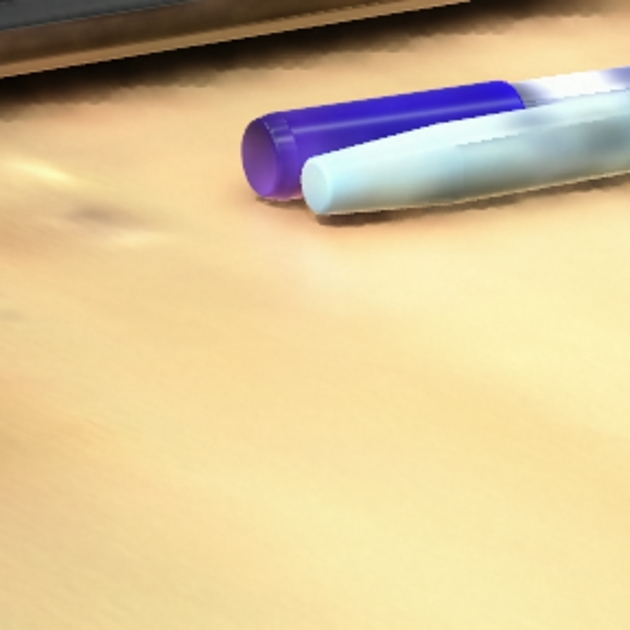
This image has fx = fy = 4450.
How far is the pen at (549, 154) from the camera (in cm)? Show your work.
Physical span ≈ 1.1 cm
Edge pixels: (541, 105), (555, 185)
Span in the image = √((555 - 541)² + (185 - 105)²) = 81 px
Distance from the camera = focal length · physical span / span in the image = 4450 · 1.1 / 81 = 60.4 cm
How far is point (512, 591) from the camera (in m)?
0.463
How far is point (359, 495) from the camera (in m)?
0.489
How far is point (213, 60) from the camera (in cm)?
65.9
